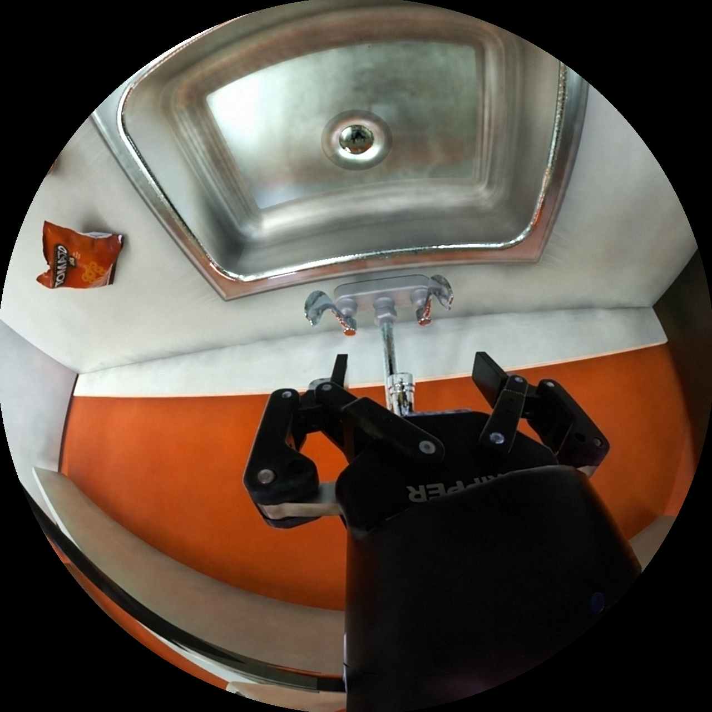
(1) distance left right from fingers to the faucet handle at (315, 300)? Round it. Write numbers in words.
Solution: Left: three inches
(2) After a 3 inches push forward along its pointing axis, is the end effector still shy of the spot at (542, 371)? Write 1 for yes and 0 for no.
Solution: 1
(3) distance from camera to the faucet handle at (315, 300)? Round it. Write numbers in words.
Solution: Nine inches
(4) Which way is the orange chip bag at (103, 251), left or right of the gripper jaws?
Solution: Left
